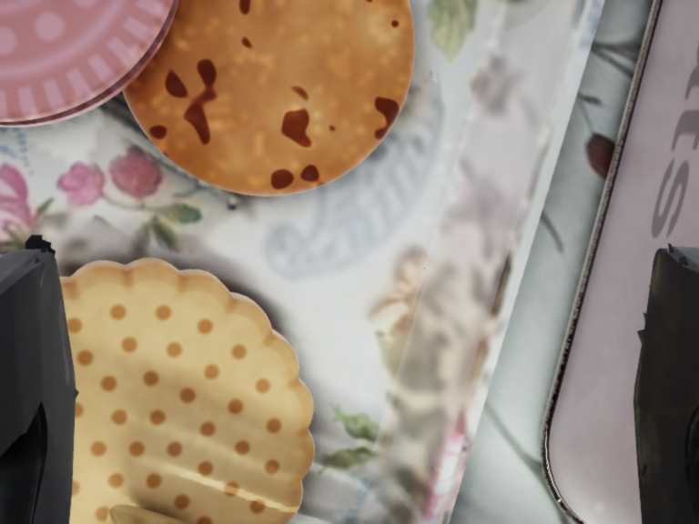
What's the camera's distance to the point at x=232, y=136? Reply in plain English.
Answer:
0.143 meters.
Give an estimate of the distance between the point at x=554, y=448 and the point at x=371, y=302. Reply in plain English.
Answer:
It's about 0.040 meters.
Does the point at x=173, y=90 lie farther from the camera than the point at x=554, y=448? (yes/no)
Answer:
No.
Depth estimate for the point at x=152, y=173, please. Reply in plain English.
Answer:
Maybe 0.152 meters.
Please report the distance between the lens and the point at x=440, y=21. Reply in plain English.
Answer:
I'd estimate 0.160 meters.
Check: the point at x=200, y=180 nearer than 0.1 meters to camera? (yes/no)
Answer:
No.
Please tell me the depth of the point at x=371, y=302 as seen from the camera. Reply in plain English.
Answer:
0.163 meters or so.
